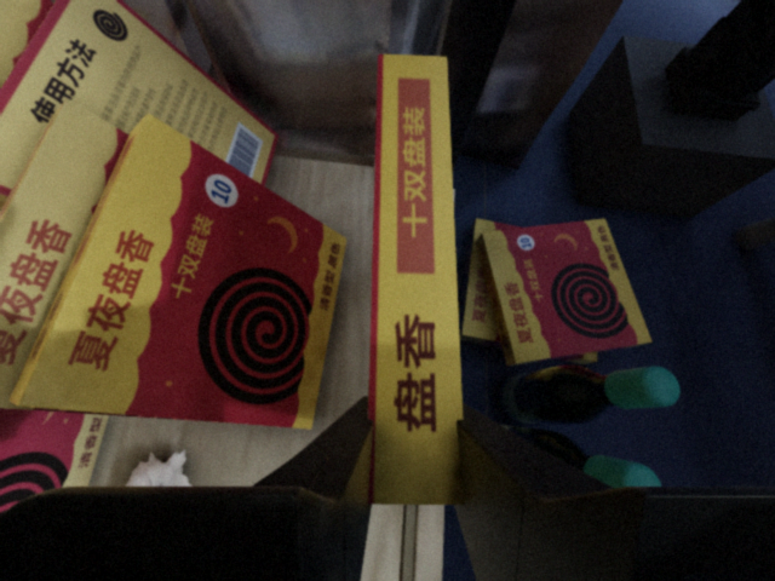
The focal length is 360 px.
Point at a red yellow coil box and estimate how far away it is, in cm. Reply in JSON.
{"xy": [405, 351], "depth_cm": 9.1}
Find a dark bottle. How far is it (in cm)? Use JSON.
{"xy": [574, 395], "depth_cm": 24.1}
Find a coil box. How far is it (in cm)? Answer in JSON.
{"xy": [474, 317], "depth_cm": 35.7}
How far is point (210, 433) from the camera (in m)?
0.231
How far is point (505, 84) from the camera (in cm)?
35.2
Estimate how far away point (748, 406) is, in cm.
37.0
